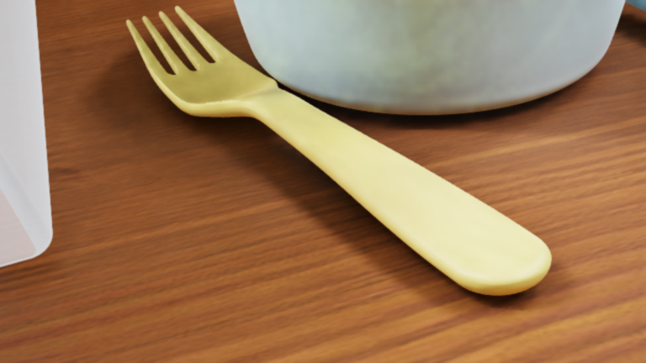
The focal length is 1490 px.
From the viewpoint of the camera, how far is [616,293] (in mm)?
300

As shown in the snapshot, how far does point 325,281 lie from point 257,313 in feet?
0.059

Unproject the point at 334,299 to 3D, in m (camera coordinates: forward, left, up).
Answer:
(0.303, -0.002, -0.024)

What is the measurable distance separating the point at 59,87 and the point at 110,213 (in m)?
0.076

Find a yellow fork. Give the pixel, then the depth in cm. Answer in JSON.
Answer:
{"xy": [410, 204], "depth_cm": 31.6}

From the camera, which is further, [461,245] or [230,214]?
[230,214]

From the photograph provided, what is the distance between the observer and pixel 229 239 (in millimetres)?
326

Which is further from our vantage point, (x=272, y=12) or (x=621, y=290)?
(x=272, y=12)

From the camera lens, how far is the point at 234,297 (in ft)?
1.000

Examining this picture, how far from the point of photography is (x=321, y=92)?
37.5 centimetres

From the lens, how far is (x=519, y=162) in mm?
353

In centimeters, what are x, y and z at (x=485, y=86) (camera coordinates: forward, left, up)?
(36.3, -4.0, 2.3)

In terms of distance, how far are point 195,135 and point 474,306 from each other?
10.5cm

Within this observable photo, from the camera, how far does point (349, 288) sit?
1.004 feet

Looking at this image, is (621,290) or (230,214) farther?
(230,214)

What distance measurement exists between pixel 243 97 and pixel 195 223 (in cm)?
4.7

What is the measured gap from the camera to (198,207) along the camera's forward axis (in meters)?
0.340

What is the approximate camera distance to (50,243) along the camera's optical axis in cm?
32.9
